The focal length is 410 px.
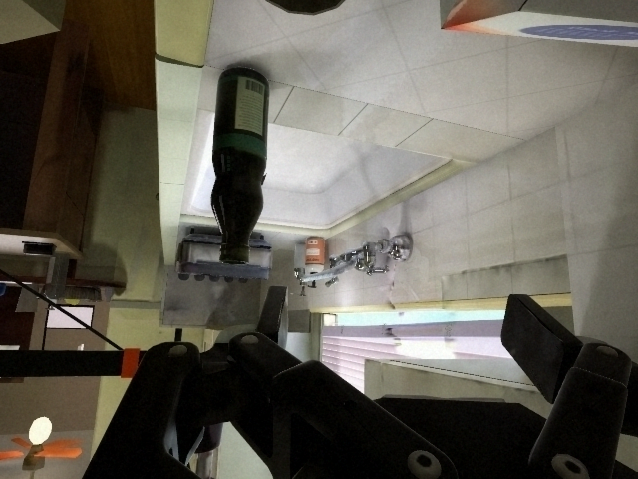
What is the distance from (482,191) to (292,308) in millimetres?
1203

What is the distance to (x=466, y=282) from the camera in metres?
0.774

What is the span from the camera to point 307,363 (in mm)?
96

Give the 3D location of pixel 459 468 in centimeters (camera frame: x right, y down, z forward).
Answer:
(2.7, 4.3, 7.7)

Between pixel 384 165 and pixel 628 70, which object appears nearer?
pixel 628 70

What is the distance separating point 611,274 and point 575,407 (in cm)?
53.3

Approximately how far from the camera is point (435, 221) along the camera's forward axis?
884 mm

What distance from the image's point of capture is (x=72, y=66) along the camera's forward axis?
168.7cm

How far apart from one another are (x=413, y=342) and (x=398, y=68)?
0.641m

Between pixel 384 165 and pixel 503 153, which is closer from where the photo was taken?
pixel 503 153

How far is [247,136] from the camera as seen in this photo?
0.475m

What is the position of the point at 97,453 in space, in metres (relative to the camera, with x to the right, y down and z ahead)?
(-0.040, 0.039, 0.074)

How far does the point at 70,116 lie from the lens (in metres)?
1.651

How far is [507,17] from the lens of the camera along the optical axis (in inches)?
7.15

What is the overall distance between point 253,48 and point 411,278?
644mm

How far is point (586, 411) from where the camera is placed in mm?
85

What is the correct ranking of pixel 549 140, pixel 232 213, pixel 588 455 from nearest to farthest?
1. pixel 588 455
2. pixel 232 213
3. pixel 549 140
